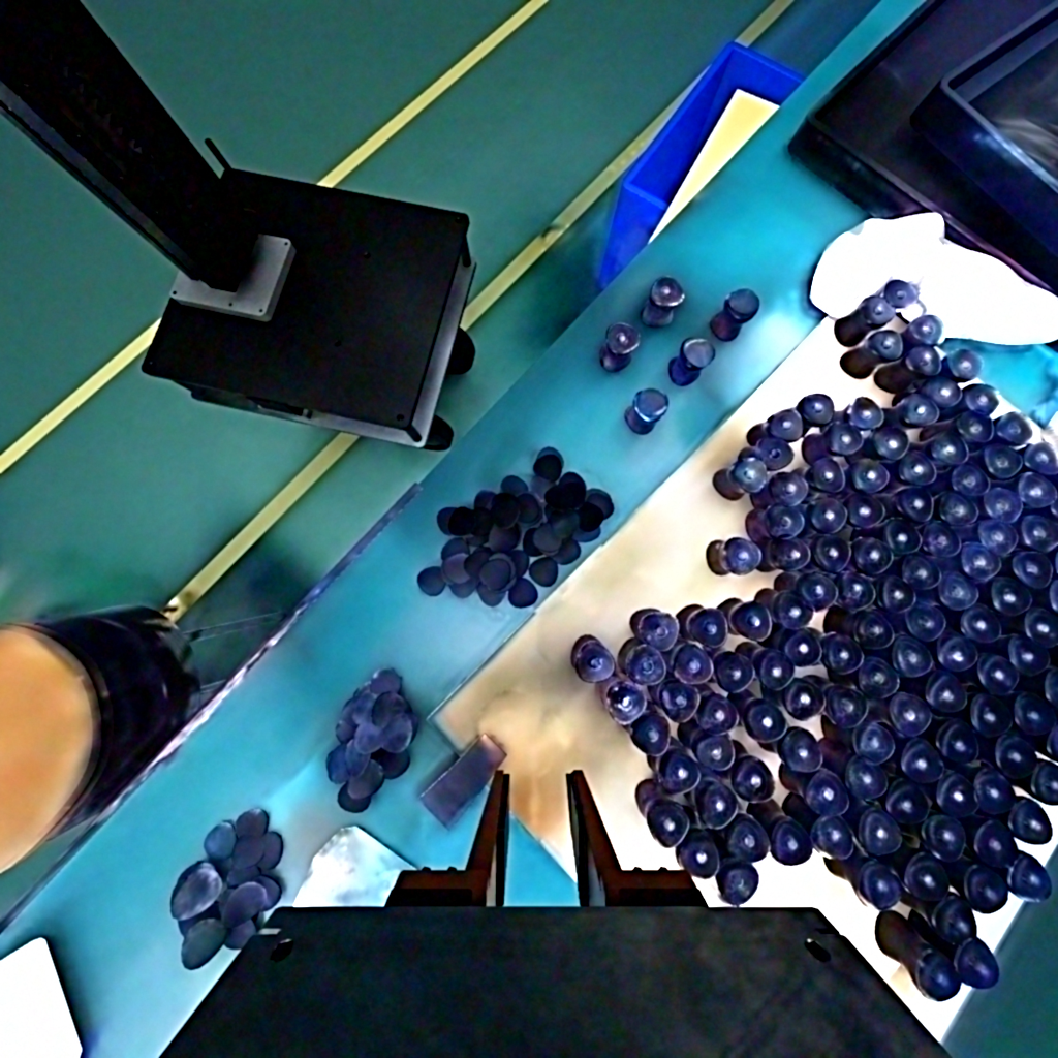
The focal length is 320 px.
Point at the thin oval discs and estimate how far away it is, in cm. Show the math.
Pixel: (372, 739)
Endpoints: (335, 730), (407, 751)
Size in pixels = √((407 − 335)² + (751 − 730)²) = 75 px
Physical size ≈ 4.7 cm
Depth = focal length × physical size ÷ size in pixels = 320 × 4.7 ÷ 75 = 20.1 cm
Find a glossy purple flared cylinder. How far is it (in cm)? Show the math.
Pixel: (593, 662)
Endpoints: (579, 637), (603, 680)
Size in pixels = √((603 − 579)² + (680 − 637)²) = 49 px
Physical size ≈ 2.9 cm
Depth = focal length × physical size ÷ size in pixels = 320 × 2.9 ÷ 49 = 18.9 cm
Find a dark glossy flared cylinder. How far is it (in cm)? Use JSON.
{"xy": [821, 470], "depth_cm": 20.2}
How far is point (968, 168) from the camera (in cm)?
23.3
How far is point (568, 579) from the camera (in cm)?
21.3
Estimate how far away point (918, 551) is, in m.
0.201
